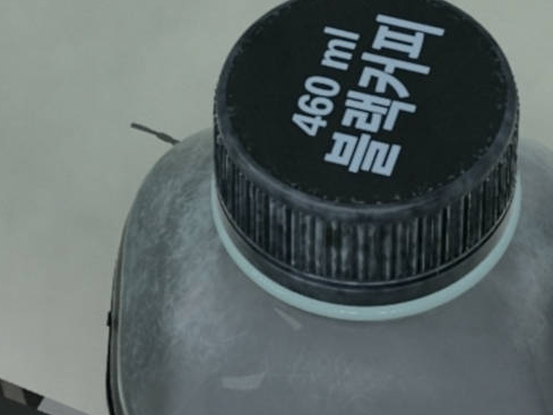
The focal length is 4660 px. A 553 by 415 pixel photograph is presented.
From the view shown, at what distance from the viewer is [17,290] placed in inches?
30.60

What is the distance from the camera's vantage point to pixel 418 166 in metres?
0.584

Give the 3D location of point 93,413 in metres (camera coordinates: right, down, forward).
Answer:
(-0.030, 0.034, 0.762)

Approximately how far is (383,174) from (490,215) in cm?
1.7

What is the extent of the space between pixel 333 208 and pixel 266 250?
16 mm

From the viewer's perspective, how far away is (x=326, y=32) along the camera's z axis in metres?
0.597

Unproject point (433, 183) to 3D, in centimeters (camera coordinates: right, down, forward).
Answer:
(2.0, -0.3, 58.2)

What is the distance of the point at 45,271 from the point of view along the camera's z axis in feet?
2.557

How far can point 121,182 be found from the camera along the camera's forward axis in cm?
79.1

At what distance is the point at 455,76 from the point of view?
1.943 ft

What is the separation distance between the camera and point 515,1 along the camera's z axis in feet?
2.670

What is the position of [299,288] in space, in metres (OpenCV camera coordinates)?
(0.003, 0.010, 0.594)

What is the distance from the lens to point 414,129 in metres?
0.587

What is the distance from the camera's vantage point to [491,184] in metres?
0.587
